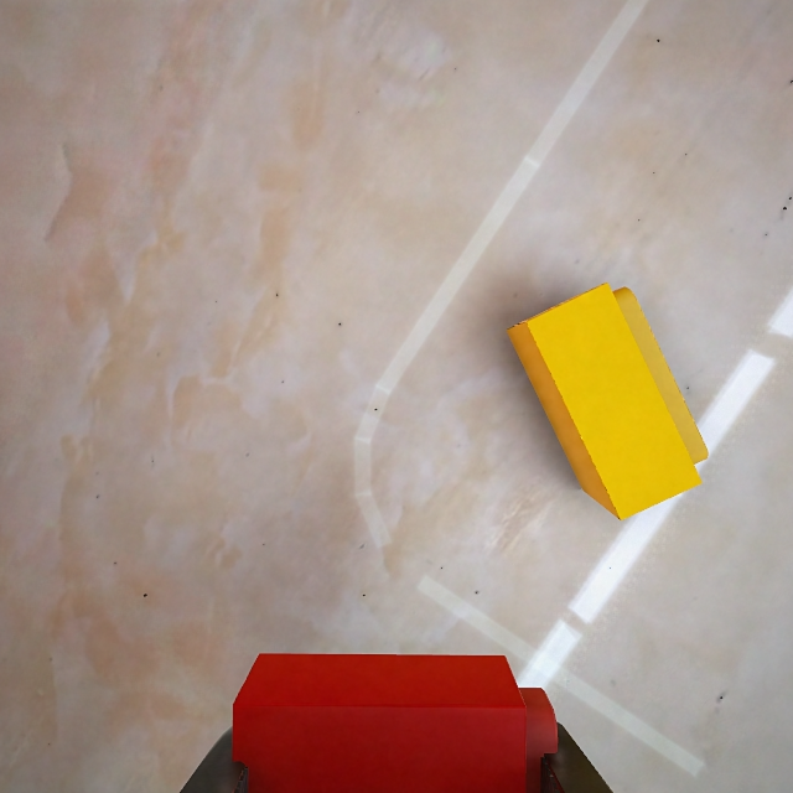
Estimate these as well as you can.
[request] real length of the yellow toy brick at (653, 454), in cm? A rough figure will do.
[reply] 5 cm
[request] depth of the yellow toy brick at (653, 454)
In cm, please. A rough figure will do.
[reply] 13 cm
